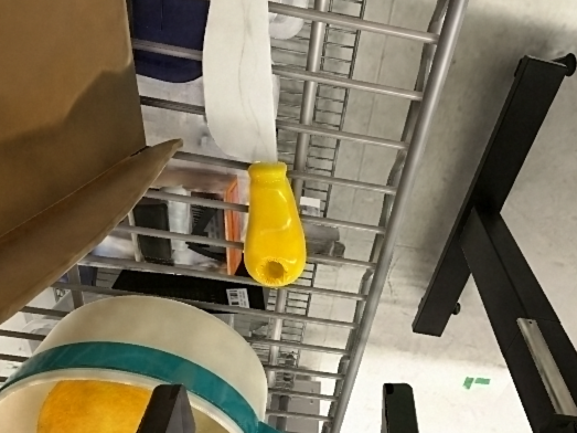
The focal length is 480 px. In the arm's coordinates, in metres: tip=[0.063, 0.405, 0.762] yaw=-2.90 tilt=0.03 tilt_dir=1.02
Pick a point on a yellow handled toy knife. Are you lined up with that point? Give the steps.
Yellow handled toy knife: at (244, 31)
Going straight down, the gripper lands at: (336, 4)
Gap right in the picture: about -0.019 m
Gap up in the picture: about 0.079 m, ignoring height (the point only appears below the landing spot because of the viewpoint)
Picture right, in the arm's axes = (cos(yaw), sin(yaw)) = (cos(-2.90), sin(-2.90)) = (-0.971, -0.239)
Picture up, in the arm's axes = (-sin(yaw), cos(yaw)) = (0.239, -0.971)
Move = gap right * picture right + gap up * picture up = -0.019 * (-0.971, -0.239) + 0.079 * (0.239, -0.971) = (0.037, -0.072) m
Target = tip + move = (0.063, 0.405) + (0.037, -0.072) = (0.100, 0.333) m
Distance to move = sqrt(0.037^2 + (-0.072)^2) = 0.081 m
Lined up (within 0.02 m)? 0.081 >= 0.02, so no
